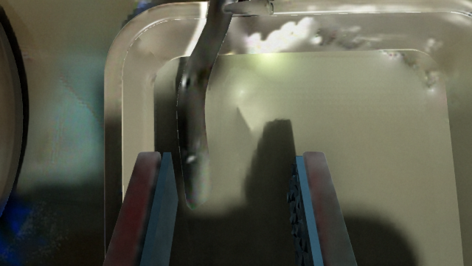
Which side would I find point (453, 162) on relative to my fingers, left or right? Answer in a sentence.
The answer is right.
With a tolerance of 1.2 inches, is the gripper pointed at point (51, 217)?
No
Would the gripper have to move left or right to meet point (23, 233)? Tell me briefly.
Left!
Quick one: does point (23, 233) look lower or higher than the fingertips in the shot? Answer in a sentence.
In the shot, point (23, 233) appears lower than the fingertips.
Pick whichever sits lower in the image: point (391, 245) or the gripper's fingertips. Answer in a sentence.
In the image, point (391, 245) appears lower than the gripper's fingertips.
